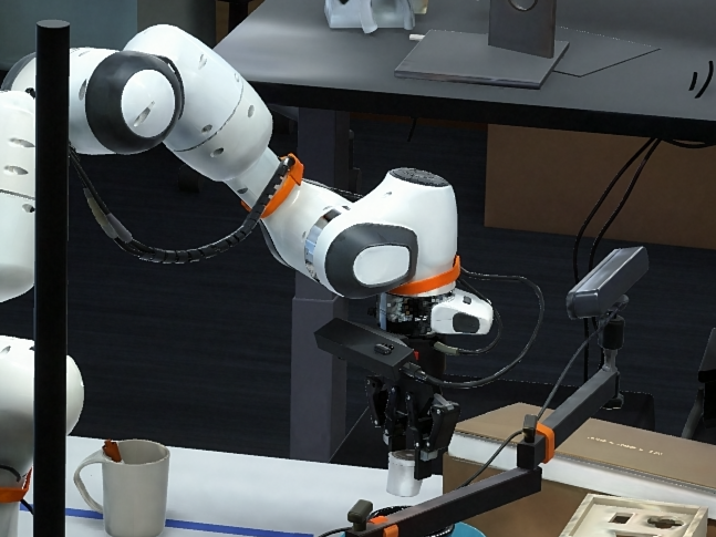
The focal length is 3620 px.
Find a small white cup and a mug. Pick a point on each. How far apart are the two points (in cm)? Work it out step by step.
Small white cup: at (405, 483), depth ≈ 414.9 cm
Mug: at (131, 513), depth ≈ 433.5 cm
Gap in the image plane ≈ 33.9 cm
Depth gap = 433.5 − 414.9 = 18.6 cm
Distance = √(gap in the image plane² + depth gap²) = √(33.9² + 18.6²) = 38.7 cm
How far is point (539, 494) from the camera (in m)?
4.287
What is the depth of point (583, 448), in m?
4.286
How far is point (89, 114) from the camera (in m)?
3.674
